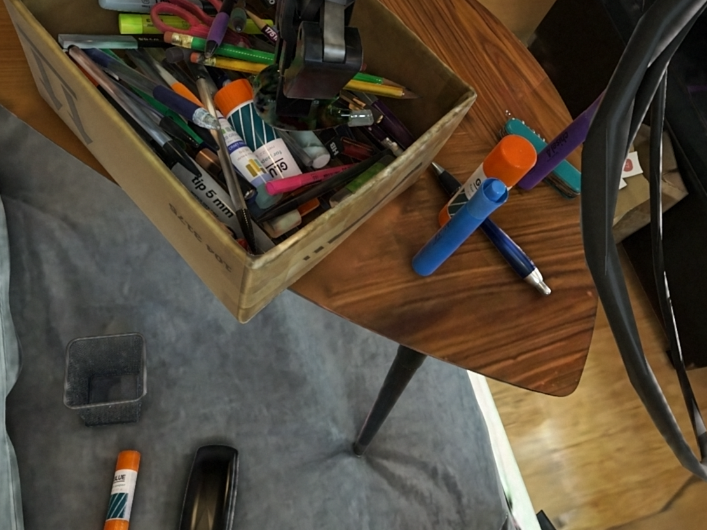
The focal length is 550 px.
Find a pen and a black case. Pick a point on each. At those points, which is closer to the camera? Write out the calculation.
Pen: pixel (84, 62), depth ≈ 36.4 cm
Black case: pixel (210, 475), depth ≈ 73.5 cm
Comparison: 36.4 < 73.5
Closer: pen
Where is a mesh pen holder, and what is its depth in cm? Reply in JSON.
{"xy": [102, 403], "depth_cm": 68.4}
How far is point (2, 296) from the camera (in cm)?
69.7
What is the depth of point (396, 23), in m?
0.383
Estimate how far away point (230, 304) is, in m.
0.359
